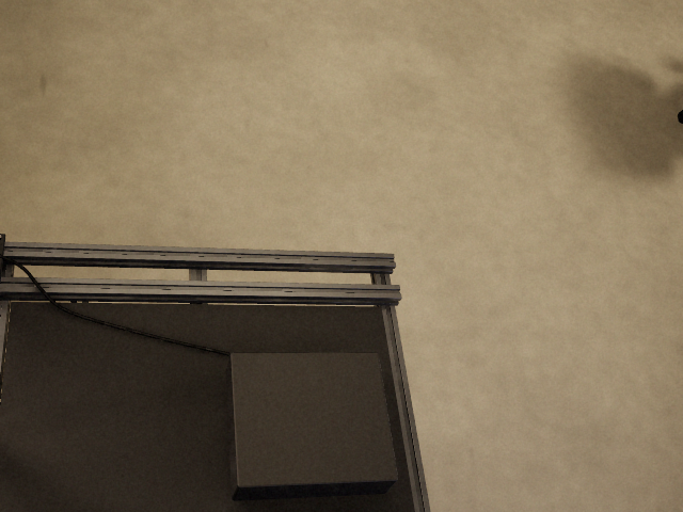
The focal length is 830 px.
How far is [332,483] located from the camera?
4.290 feet

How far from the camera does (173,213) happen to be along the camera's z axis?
249.6 centimetres

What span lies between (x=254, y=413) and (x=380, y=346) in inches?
12.12

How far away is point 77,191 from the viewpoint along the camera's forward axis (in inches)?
96.92

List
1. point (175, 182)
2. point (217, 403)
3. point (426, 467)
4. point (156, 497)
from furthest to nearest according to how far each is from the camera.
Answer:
point (175, 182), point (426, 467), point (217, 403), point (156, 497)

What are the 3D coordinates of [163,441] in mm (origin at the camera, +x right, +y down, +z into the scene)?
(-289, 301, 1351)

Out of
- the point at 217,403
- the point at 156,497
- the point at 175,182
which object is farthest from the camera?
the point at 175,182

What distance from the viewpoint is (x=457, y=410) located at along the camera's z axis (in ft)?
7.68

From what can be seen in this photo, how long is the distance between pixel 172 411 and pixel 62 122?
1.51 m

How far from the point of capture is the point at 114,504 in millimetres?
1280

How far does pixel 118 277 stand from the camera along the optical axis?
2.33 meters

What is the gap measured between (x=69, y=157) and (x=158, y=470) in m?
1.46

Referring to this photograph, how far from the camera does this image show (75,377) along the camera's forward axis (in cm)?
137.5

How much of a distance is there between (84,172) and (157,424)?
1345 mm

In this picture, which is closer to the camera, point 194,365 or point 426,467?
point 194,365

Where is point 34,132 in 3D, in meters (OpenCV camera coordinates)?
(-0.941, -0.378, 2.547)

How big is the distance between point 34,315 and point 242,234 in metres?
1.13

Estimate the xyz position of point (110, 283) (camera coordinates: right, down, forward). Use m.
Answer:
(-0.405, 0.048, 1.457)

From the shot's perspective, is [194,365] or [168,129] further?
[168,129]

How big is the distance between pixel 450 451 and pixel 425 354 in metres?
0.30

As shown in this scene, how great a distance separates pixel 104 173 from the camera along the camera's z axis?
8.272 feet

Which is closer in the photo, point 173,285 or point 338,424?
point 338,424

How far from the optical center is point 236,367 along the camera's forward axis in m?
1.38
